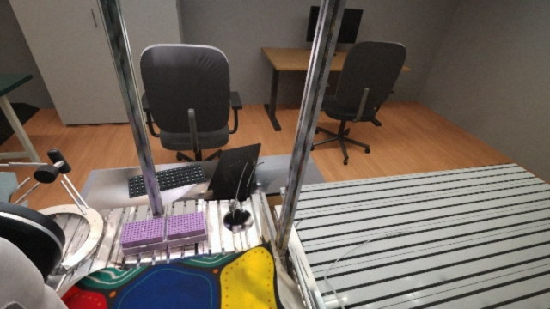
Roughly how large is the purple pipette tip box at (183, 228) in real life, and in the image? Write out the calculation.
Actual size ≈ 11.8 cm
Opposite edges: (165, 231), (206, 225)
Size in the image = √((206 − 165)² + (231 − 225)²) = 41 px
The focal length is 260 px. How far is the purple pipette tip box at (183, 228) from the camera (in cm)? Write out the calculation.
Distance = focal length × actual size ÷ size in the image = 260 × 11.8 ÷ 41 = 74.8 cm
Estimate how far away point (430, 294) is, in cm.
66.8
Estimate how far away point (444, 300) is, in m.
0.670
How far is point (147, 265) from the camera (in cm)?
74.1
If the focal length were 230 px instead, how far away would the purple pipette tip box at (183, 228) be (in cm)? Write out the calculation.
Distance = focal length × actual size ÷ size in the image = 230 × 11.8 ÷ 41 = 66.2 cm
